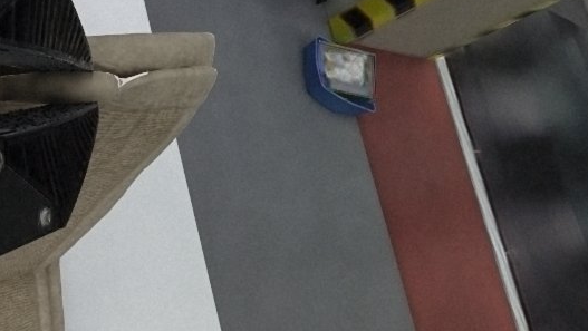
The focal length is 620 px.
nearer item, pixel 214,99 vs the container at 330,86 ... pixel 214,99
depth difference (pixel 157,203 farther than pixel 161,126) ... 30.4 centimetres
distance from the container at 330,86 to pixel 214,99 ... 50.9 centimetres
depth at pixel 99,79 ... 19.6 centimetres
